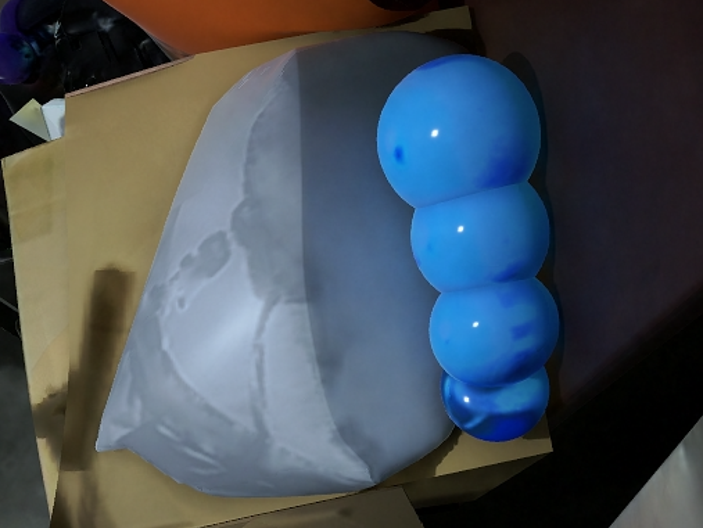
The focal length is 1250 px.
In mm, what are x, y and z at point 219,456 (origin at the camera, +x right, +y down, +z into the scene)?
(-126, 185, 1189)

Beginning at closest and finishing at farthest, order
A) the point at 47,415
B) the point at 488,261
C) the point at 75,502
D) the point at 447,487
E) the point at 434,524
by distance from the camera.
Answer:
the point at 488,261
the point at 75,502
the point at 47,415
the point at 447,487
the point at 434,524

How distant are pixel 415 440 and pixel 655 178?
42.3cm

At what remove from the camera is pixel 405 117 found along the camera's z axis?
1140 millimetres

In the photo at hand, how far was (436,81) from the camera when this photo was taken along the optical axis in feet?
3.722

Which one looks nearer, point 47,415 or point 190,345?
point 190,345

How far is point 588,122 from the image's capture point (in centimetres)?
103.7

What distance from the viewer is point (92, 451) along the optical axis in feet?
4.102

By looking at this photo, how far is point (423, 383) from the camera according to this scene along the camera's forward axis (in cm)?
123.5

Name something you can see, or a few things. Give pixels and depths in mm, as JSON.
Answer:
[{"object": "blue inflatable", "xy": [488, 245], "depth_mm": 1141}]

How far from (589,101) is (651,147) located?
0.140 meters

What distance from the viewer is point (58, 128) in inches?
60.00

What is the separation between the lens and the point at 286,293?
45.64 inches

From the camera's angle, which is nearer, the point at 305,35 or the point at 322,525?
the point at 322,525

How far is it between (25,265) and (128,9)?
31.2 cm

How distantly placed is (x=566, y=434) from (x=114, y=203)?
114.0cm

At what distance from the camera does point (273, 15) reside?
1340mm

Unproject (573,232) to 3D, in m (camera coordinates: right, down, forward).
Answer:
(0.199, -0.029, 1.121)
